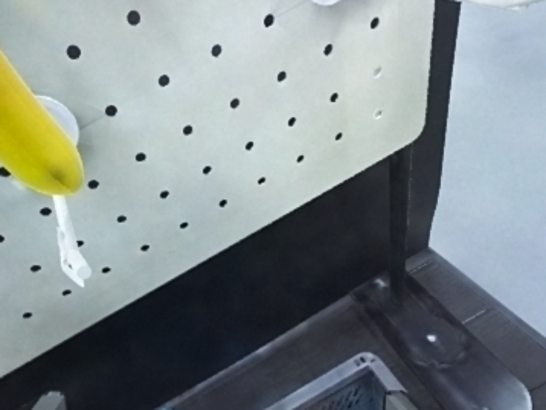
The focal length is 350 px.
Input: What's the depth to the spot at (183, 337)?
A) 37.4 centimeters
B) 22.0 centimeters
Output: A
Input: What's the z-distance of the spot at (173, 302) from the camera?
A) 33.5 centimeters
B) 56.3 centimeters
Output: A
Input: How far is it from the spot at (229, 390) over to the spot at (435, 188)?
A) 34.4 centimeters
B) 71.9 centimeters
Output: A
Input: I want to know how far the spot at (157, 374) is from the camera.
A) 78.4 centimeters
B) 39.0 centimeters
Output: B
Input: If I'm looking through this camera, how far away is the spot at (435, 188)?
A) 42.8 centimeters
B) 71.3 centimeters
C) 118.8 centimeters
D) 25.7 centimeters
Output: A
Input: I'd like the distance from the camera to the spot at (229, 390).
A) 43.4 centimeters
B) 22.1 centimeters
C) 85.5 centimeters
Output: A
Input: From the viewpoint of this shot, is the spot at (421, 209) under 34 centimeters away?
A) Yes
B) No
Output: B
